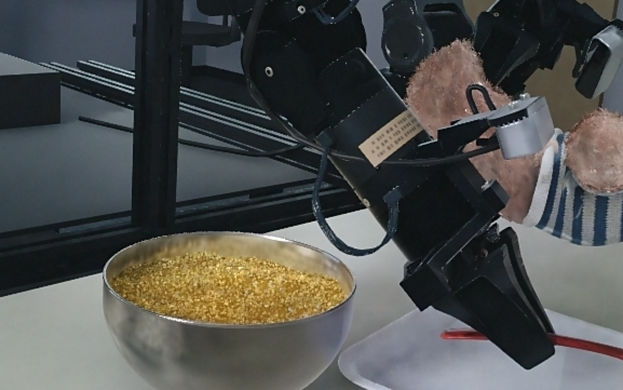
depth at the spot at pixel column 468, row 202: 0.551 m
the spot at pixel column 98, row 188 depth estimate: 0.959 m
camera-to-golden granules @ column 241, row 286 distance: 0.566 m
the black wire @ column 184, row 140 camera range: 1.161 m
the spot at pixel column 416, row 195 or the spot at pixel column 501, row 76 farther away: The spot at pixel column 501, row 76
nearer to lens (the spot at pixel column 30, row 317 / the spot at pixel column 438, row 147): The spot at pixel column 438, row 147
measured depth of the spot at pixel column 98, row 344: 0.611 m
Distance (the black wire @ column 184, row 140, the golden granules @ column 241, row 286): 0.619 m
